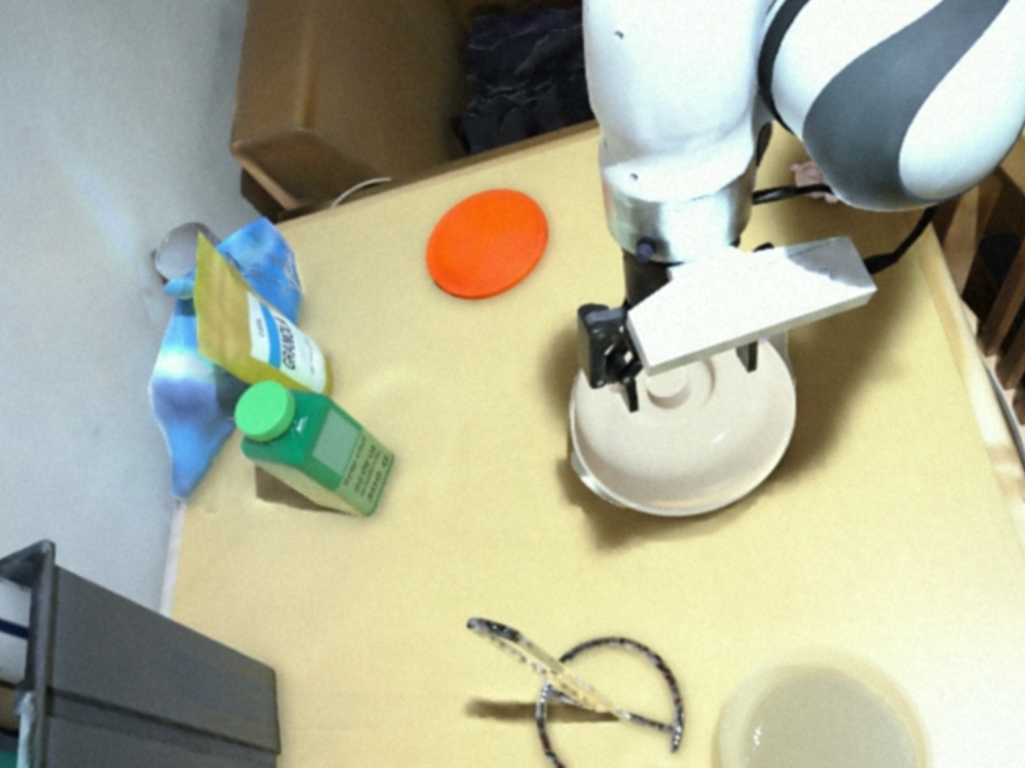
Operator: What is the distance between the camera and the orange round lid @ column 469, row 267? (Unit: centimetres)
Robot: approximately 113.1 centimetres
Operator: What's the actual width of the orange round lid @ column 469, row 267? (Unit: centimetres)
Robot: approximately 15.6 centimetres
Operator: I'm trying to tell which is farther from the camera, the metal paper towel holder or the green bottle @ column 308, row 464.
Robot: the green bottle
